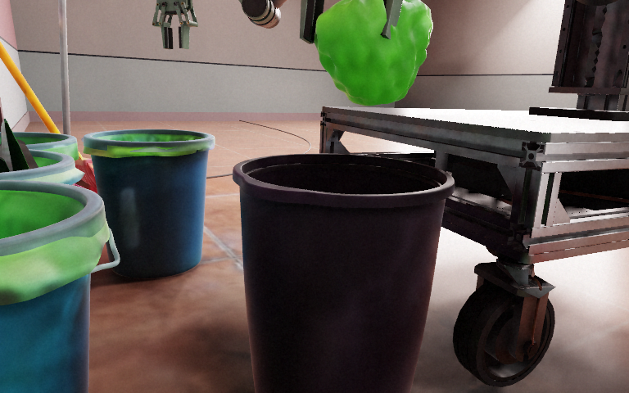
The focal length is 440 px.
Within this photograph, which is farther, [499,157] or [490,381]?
[490,381]

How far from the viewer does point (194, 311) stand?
0.80m

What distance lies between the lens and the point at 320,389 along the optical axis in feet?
1.53

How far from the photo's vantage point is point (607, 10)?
796 mm

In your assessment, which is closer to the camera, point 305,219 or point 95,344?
point 305,219

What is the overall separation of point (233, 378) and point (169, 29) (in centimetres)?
84.7

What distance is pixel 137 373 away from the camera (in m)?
0.62

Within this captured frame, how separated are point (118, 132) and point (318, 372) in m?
0.78

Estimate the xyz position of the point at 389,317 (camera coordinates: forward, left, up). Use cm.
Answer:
(45.0, -7.7, -12.4)

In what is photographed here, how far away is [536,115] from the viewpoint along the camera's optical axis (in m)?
0.86

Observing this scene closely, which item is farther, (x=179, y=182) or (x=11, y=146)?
(x=179, y=182)

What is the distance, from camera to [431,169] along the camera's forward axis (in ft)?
1.82

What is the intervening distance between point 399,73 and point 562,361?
1.782 ft

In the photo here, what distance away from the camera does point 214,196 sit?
1.63m

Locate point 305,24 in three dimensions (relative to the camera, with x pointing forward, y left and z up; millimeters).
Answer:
(457, 10, 179)

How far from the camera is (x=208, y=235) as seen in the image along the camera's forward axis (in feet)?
3.96

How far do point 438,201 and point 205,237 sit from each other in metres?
0.86
